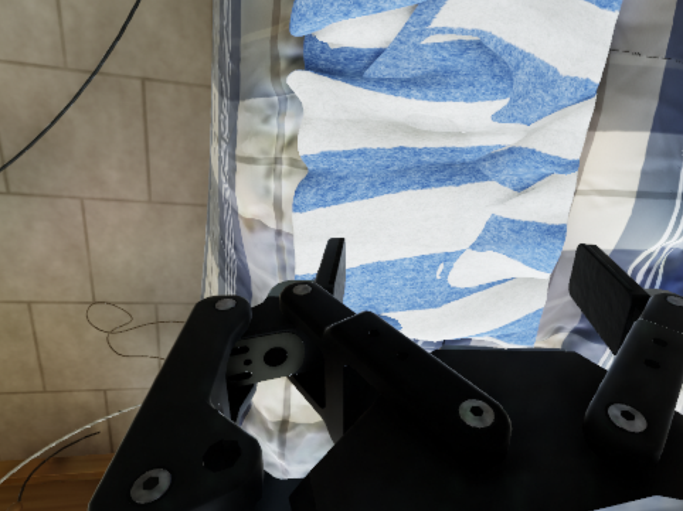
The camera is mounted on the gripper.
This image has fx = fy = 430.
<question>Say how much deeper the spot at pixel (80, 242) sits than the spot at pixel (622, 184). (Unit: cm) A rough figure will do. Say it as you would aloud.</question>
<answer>seventy-two centimetres</answer>
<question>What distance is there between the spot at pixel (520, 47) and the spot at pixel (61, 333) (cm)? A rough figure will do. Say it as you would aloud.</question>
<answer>one hundred thirty-five centimetres</answer>
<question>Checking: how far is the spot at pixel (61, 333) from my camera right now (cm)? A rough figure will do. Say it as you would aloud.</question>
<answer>one hundred twenty-seven centimetres</answer>
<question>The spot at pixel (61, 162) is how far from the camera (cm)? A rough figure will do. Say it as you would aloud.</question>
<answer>one hundred five centimetres</answer>
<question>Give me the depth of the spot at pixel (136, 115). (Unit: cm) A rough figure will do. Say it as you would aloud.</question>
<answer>one hundred two centimetres</answer>
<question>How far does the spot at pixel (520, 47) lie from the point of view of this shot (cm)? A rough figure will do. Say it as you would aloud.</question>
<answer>thirty-three centimetres</answer>
